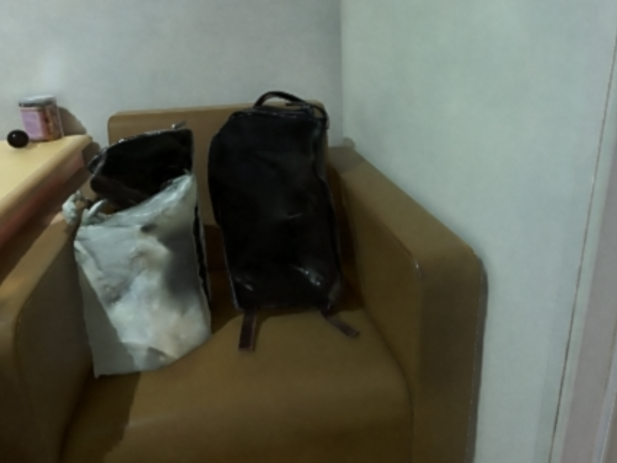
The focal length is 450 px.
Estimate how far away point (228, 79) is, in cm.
136.5
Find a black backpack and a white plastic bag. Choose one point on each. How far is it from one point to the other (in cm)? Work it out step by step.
Black backpack: pixel (296, 238), depth ~ 97.4 cm
White plastic bag: pixel (135, 331), depth ~ 79.9 cm
Difference in the image plane ~ 30.7 cm
Depth difference = 97.4 - 79.9 = 17.5 cm
Straight-line distance = sqrt(difference in the image plane**2 + depth difference**2) = sqrt(30.7**2 + 17.5**2) = 35.3 cm
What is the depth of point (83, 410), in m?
0.738
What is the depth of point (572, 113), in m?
0.522
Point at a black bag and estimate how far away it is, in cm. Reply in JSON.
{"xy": [128, 173], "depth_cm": 83.9}
